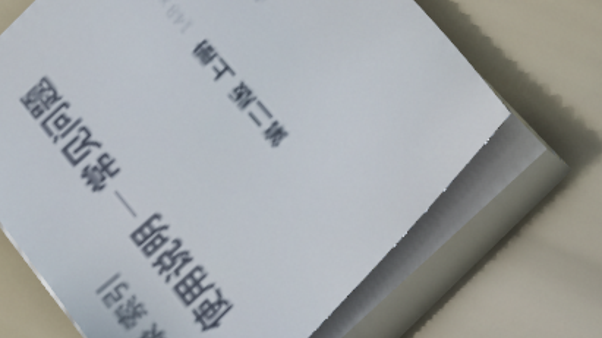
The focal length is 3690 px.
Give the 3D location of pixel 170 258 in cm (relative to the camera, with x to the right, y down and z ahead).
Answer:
(-3.8, 2.6, 106.5)

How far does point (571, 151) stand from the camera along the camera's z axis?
3.361 feet

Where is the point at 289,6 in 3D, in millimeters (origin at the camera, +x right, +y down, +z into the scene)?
(-3, -48, 1082)

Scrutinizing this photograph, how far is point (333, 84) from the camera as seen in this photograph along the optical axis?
3.469ft

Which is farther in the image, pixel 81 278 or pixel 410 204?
pixel 81 278

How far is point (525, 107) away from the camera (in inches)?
40.98

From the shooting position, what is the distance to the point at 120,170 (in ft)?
3.581

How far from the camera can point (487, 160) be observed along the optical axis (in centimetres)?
102.1

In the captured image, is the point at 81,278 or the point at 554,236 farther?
the point at 81,278

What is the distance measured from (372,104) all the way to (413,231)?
43mm

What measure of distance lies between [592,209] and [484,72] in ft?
0.213

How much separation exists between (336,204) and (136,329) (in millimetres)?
73

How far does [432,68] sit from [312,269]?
0.219 ft

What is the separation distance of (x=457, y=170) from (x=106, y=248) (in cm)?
12.8

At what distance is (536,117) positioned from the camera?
1037 millimetres

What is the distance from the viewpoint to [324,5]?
107.4 centimetres

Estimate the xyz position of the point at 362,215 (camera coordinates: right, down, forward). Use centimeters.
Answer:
(1.7, 1.3, 102.3)

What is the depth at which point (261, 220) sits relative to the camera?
1049 mm

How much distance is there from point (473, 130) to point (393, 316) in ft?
0.190

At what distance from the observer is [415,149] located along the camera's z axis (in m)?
1.022

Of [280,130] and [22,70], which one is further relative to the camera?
[22,70]
